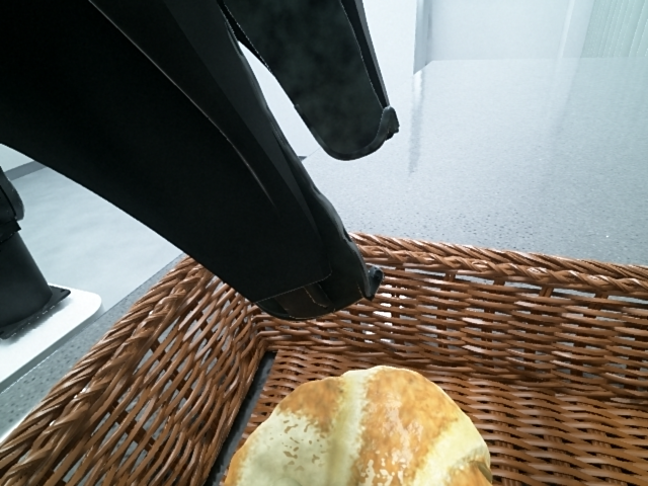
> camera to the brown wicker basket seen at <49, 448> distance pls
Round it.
13 centimetres
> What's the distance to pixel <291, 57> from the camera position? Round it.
13 centimetres
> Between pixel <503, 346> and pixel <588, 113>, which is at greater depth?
pixel <588, 113>
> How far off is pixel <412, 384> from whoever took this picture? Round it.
13 centimetres
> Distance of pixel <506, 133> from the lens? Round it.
56 centimetres
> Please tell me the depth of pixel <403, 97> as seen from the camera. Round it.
80 centimetres
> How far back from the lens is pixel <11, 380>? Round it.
36 centimetres
